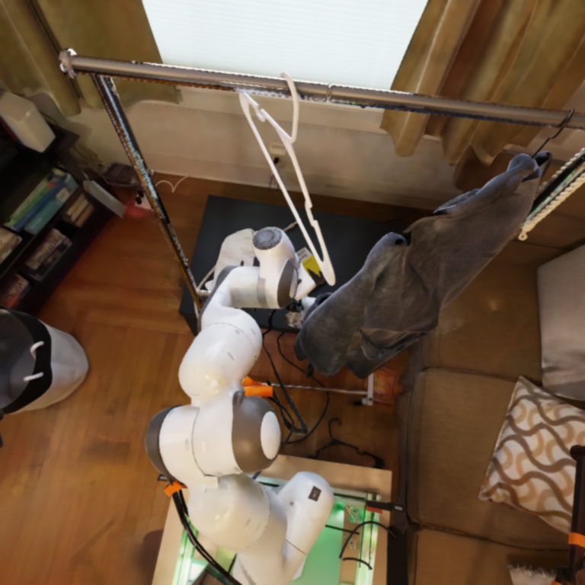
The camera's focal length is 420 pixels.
What's the range from the camera to the white hanger at (330, 276)? The camera is 0.67 meters from the white hanger at (330, 276).
What's the extra depth of the spot at pixel (292, 462) beyond the dark garment at (382, 302)? Just about 0.53 meters.
how far past the clothes rack at (111, 103) is the rope at (529, 225), depth-wise My estimate is 0.16 meters.
